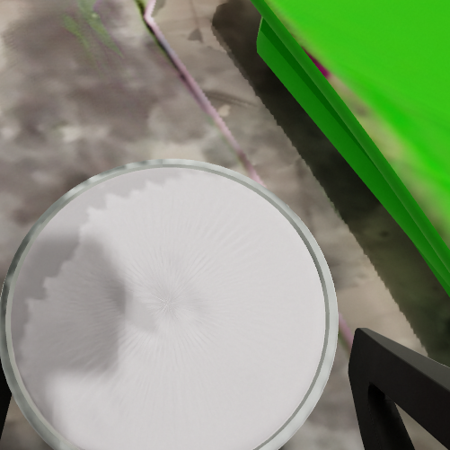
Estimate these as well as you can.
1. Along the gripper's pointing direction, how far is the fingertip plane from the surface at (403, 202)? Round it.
The surface at (403, 202): 0.06 meters.
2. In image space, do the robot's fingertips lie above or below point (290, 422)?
The robot's fingertips appear above point (290, 422) in the image.
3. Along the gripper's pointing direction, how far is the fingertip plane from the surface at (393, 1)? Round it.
The surface at (393, 1): 0.12 meters.
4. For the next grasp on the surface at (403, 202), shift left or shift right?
The surface at (403, 202)? right.
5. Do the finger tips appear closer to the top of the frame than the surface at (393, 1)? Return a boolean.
False.
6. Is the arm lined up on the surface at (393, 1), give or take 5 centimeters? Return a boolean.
False
